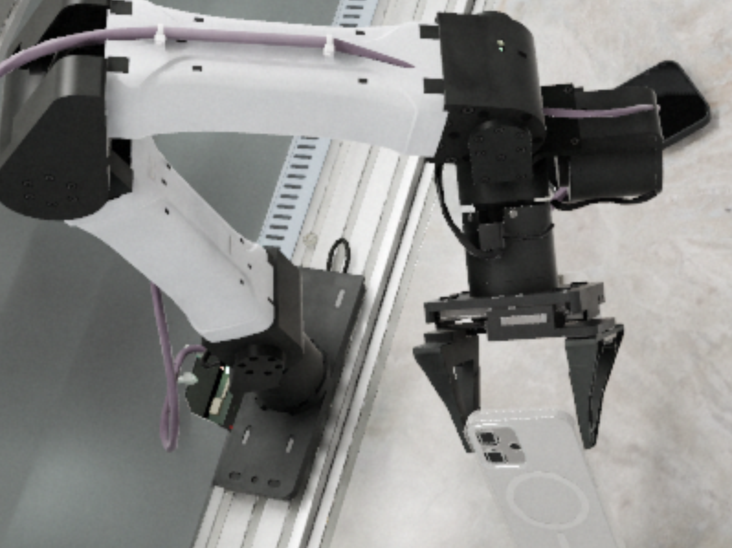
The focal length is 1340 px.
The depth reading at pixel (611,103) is 79.9 cm.
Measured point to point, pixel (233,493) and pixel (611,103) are 48.0 cm apart.
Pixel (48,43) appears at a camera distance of 72.0 cm.
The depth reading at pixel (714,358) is 101.1 cm.
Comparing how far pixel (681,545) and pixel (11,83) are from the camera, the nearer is pixel (11,83).
